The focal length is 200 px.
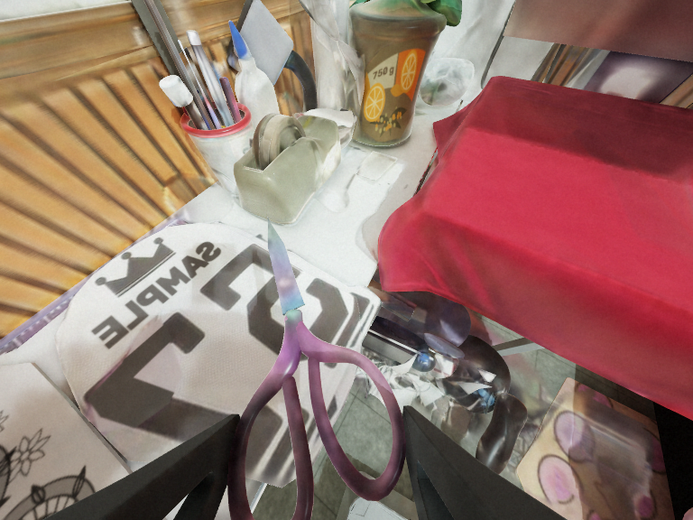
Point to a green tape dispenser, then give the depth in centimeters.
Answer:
(313, 157), 28.9 centimeters

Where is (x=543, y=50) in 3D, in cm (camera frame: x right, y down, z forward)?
(43.8, -46.6, 44.5)

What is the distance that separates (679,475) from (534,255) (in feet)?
4.732

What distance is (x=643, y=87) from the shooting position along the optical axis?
0.320 metres

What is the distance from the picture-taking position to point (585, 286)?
170mm

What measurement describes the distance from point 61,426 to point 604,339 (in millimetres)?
491

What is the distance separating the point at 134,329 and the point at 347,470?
0.260 meters

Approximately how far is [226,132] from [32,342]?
11.72 inches

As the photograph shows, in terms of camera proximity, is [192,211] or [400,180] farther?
[400,180]

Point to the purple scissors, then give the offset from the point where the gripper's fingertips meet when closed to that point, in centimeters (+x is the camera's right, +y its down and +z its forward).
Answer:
(310, 348), offset (-0.6, -2.5, 0.9)

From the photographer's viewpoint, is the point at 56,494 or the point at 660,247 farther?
the point at 660,247

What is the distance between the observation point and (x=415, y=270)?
258 mm

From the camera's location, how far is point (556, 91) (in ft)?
1.052

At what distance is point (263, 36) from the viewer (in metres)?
0.282

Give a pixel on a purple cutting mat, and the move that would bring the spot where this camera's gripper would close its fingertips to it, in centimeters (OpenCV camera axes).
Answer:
(38, 324), offset (-31.7, 0.7, 13.8)

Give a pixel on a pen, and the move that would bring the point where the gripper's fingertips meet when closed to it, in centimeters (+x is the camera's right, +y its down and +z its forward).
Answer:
[172,50], offset (-16.8, -27.5, 13.0)

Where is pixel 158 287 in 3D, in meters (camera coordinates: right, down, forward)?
(-0.218, 0.032, 0.233)

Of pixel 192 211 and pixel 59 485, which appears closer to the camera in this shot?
pixel 59 485

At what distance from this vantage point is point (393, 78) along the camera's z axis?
0.331m

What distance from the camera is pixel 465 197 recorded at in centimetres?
20.1

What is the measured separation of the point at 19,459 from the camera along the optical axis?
15.4 centimetres
